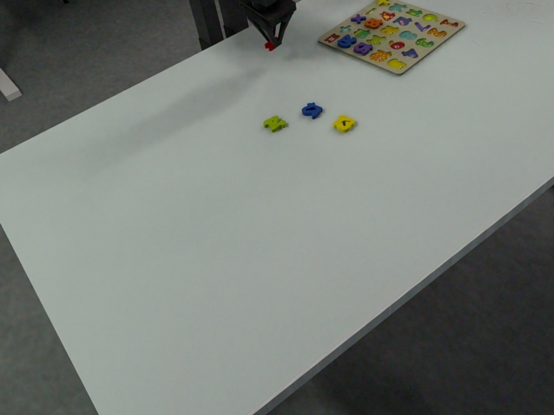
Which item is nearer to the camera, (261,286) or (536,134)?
(261,286)

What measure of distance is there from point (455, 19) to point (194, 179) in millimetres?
666

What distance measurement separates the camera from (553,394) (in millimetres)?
1397

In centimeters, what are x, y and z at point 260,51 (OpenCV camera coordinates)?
(-3.6, -34.6, 120.0)

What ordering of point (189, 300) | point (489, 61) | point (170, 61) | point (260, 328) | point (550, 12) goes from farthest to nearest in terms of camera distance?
point (170, 61), point (550, 12), point (489, 61), point (189, 300), point (260, 328)

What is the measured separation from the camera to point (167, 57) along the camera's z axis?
2.77 meters

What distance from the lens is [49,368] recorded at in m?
1.66

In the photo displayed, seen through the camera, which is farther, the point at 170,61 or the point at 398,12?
the point at 170,61

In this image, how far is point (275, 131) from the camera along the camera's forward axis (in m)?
1.01

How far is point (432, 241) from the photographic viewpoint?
794mm

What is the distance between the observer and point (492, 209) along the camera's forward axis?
81.7 cm

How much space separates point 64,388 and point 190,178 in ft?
3.28

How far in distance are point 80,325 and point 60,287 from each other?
87mm

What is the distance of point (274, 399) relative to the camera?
67.5cm

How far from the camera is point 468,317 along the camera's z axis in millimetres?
1574

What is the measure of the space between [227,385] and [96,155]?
1.816ft

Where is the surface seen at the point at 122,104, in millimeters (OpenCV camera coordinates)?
(-325, -218, 1141)
